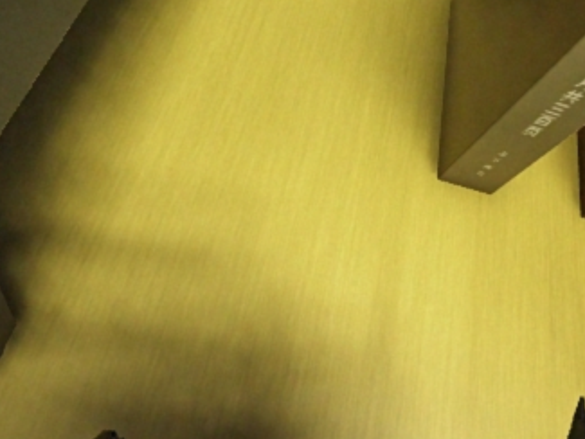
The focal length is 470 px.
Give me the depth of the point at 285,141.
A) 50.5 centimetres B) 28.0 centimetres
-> B) 28.0 centimetres
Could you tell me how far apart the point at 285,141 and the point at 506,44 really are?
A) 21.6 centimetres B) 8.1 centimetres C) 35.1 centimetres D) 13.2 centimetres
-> D) 13.2 centimetres
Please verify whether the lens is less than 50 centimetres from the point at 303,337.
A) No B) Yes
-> B) Yes
